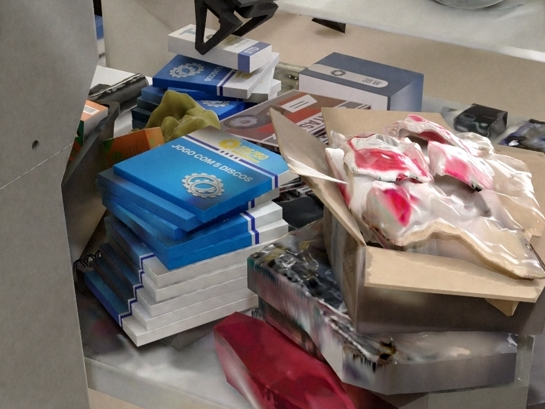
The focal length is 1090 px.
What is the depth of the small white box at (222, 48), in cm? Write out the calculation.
Physical size ~ 13.4 cm
Endpoints: (167, 35), (270, 61)
Apparent size = sqrt((270 - 167)**2 + (61 - 35)**2) = 106 px
Distance from the camera = focal length * physical size / apparent size = 1090 * 13.4 / 106 = 137.8 cm
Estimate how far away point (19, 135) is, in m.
0.74
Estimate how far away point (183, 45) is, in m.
1.35
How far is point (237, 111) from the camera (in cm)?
132.4
